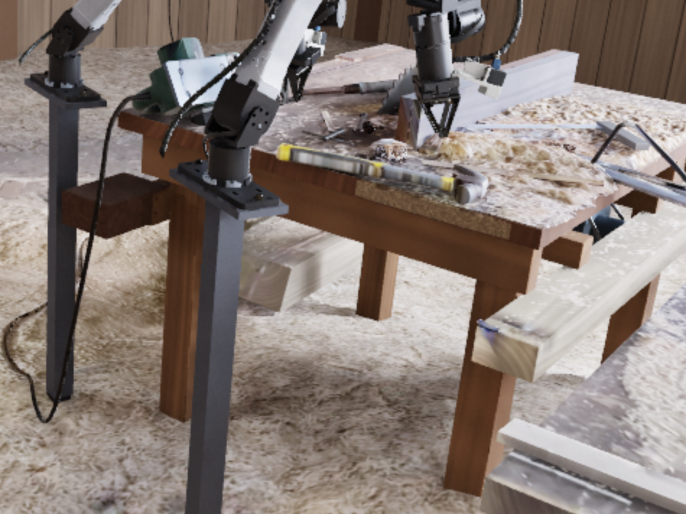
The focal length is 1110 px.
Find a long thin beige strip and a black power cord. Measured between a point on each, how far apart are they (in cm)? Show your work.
Long thin beige strip: pixel (576, 179), depth ~ 182.0 cm
Black power cord: pixel (55, 406), depth ~ 217.7 cm
Difference in the image plane ~ 100.2 cm
Depth difference = 217.7 - 182.0 = 35.7 cm
Total distance = sqrt(difference in the image plane**2 + depth difference**2) = sqrt(100.2**2 + 35.7**2) = 106.4 cm
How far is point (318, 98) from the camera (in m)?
2.294
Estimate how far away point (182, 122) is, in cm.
205.7
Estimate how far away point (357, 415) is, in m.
2.235
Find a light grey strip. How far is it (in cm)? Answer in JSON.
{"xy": [659, 490], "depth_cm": 120.2}
